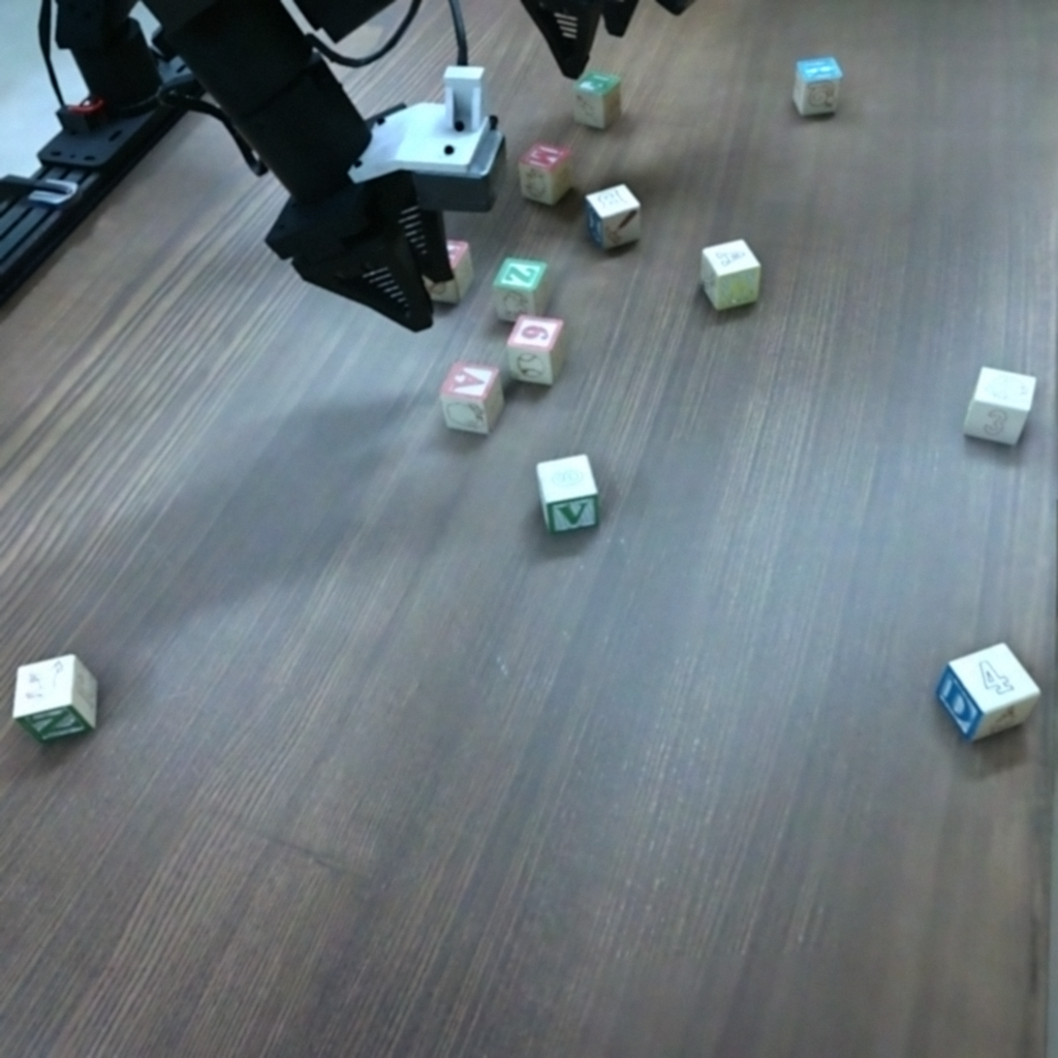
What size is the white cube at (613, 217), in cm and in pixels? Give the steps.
True size: about 3.9 cm
Edge pixels: (605, 191), (621, 243)
Size in pixels = sqrt((621 - 605)^2 + (243 - 191)^2) = 54 px
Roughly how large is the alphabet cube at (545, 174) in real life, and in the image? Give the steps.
True size: about 4.6 cm
Edge pixels: (543, 143), (547, 203)
Size in pixels = sqrt((547 - 543)^2 + (203 - 143)^2) = 60 px
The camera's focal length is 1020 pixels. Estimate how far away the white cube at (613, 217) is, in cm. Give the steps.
Depth = focal length * true size / size in pixels = 1020 * 3.9 / 54 = 73.7 cm
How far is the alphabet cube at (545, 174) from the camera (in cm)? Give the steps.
Depth = focal length * true size / size in pixels = 1020 * 4.6 / 60 = 78.2 cm
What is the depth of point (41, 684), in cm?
52.5
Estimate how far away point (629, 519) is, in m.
0.594
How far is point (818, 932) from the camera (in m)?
0.443
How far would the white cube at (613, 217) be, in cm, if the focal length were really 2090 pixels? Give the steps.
Depth = focal length * true size / size in pixels = 2090 * 3.9 / 54 = 150.9 cm
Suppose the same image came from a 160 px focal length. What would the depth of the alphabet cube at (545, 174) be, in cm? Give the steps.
Depth = focal length * true size / size in pixels = 160 * 4.6 / 60 = 12.3 cm
